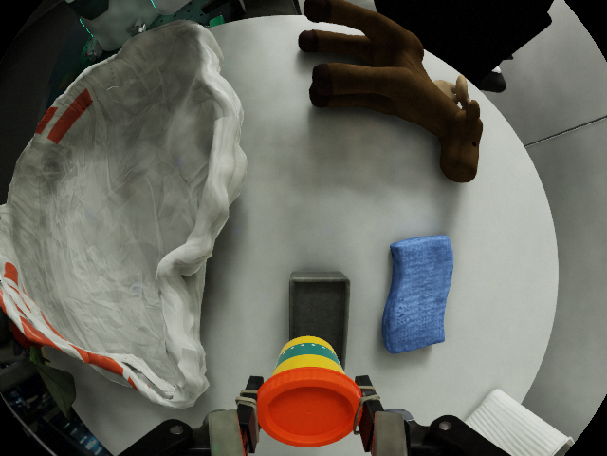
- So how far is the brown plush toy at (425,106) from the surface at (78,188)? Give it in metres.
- roughly 0.403 m
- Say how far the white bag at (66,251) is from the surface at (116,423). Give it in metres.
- roughly 0.290 m
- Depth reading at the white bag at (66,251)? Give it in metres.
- roughly 0.206 m
